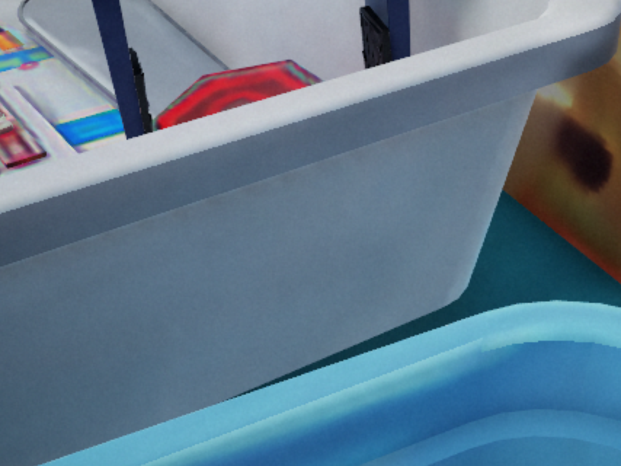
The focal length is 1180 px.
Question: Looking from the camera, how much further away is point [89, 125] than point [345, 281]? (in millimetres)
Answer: 116 millimetres

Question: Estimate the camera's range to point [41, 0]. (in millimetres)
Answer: 513 millimetres

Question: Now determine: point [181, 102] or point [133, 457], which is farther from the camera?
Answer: point [181, 102]

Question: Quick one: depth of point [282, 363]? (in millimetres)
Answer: 332 millimetres

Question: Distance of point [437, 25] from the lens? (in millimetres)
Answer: 366 millimetres

